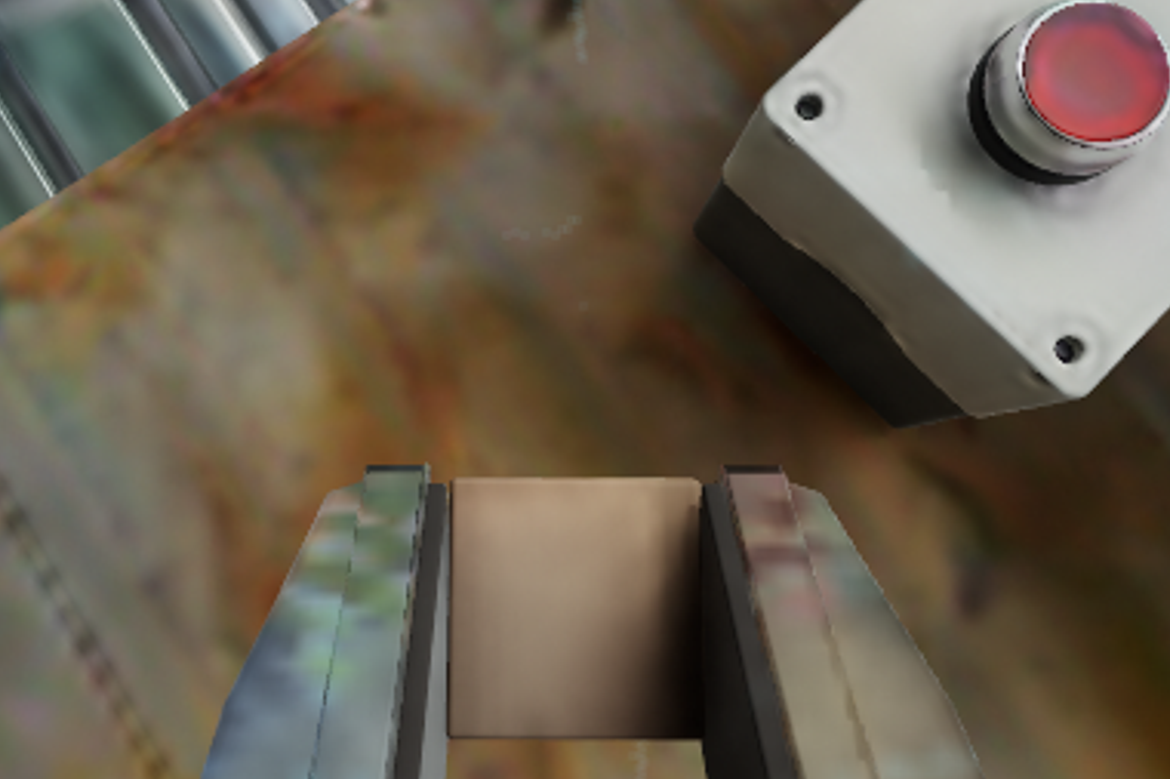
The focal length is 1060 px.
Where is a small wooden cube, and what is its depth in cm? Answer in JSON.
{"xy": [531, 583], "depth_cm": 8.1}
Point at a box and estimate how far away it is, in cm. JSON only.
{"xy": [1119, 143], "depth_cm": 16.6}
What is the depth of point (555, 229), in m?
0.266
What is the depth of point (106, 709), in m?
0.247
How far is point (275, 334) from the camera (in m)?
0.262
